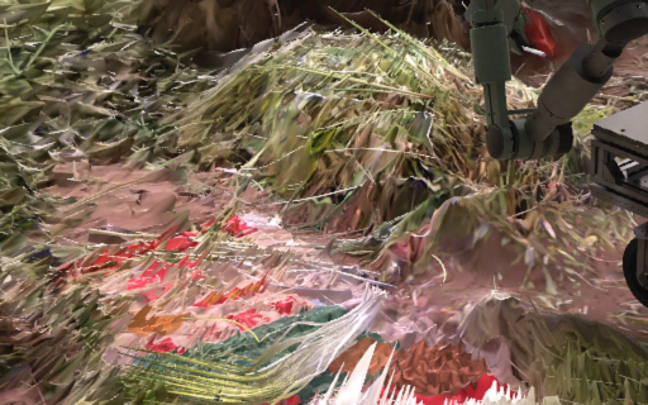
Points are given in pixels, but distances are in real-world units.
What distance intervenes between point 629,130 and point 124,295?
978 millimetres

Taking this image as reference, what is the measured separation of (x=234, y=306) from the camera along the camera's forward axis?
4062 mm

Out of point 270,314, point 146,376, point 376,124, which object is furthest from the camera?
point 376,124

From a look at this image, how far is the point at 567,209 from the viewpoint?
14.053ft

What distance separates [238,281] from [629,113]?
31.67 inches

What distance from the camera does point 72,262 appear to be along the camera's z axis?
4137 mm

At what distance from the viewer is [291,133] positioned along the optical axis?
14.837 ft

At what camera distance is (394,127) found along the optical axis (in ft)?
14.253

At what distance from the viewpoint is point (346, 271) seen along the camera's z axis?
4.173 metres

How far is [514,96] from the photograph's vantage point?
4.548m

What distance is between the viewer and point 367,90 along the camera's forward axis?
14.602 ft

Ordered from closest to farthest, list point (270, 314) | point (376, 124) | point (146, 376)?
1. point (146, 376)
2. point (270, 314)
3. point (376, 124)

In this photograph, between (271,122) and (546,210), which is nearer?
(546,210)

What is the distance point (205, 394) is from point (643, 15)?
0.972m

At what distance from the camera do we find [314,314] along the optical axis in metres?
4.023

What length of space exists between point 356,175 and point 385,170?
75mm

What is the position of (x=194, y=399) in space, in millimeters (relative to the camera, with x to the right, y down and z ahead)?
(-218, 331, 3754)

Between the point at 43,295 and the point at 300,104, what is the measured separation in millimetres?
743

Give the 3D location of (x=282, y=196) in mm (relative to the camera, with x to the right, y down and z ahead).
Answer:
(-83, -11, 4500)

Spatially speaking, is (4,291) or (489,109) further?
(4,291)

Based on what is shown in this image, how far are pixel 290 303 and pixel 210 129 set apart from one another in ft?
2.643

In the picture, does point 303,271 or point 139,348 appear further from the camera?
point 303,271

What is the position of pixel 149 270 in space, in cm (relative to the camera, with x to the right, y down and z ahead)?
(-32.6, 12.7, 417.8)
